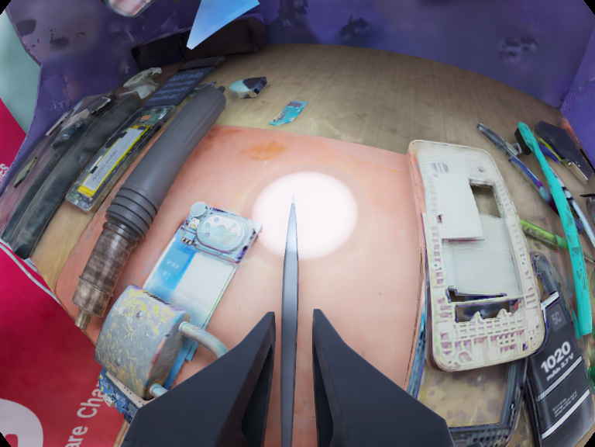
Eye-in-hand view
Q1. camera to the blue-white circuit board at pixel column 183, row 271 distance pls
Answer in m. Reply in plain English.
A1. The estimated depth of the blue-white circuit board at pixel column 183, row 271 from the camera is 0.127 m.

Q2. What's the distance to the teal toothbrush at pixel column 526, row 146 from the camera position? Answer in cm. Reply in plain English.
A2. Measured from the camera, the teal toothbrush at pixel column 526, row 146 is 14.0 cm away.

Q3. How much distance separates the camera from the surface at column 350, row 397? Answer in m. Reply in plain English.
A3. From where the picture was taken, the surface at column 350, row 397 is about 0.042 m away.

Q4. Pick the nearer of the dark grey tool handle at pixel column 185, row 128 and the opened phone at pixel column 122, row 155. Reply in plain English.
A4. Checking the dark grey tool handle at pixel column 185, row 128 against the opened phone at pixel column 122, row 155, the one with less depth is the dark grey tool handle.

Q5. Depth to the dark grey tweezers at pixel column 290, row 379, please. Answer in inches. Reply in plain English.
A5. The dark grey tweezers at pixel column 290, row 379 lies at roughly 3.7 in from the camera.

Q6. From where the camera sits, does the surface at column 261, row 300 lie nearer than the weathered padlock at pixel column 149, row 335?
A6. No

